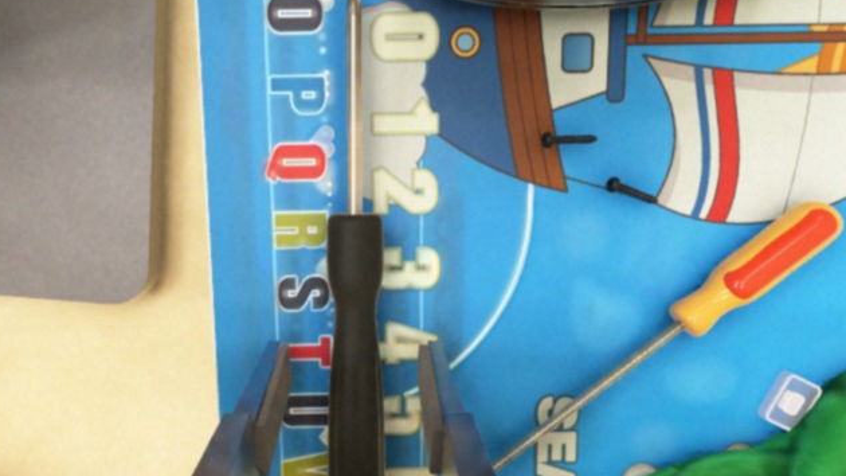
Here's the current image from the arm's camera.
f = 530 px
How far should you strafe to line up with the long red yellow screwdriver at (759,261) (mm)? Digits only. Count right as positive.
131
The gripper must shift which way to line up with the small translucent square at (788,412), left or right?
right
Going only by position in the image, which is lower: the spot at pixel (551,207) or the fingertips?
The fingertips
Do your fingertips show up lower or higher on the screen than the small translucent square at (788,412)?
Higher
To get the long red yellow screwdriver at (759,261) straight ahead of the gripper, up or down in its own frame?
up
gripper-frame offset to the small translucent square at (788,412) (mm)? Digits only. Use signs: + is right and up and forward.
[154, -25, 7]
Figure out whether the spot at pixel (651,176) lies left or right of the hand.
right
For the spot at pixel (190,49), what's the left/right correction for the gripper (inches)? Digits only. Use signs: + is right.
-5.6
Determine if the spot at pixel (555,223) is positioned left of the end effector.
No
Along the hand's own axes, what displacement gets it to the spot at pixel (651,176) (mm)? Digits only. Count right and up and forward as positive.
[102, 55, 30]
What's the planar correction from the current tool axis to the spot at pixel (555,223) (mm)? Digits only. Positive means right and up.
[69, 39]
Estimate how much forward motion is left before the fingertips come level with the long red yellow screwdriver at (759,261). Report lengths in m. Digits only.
0.009
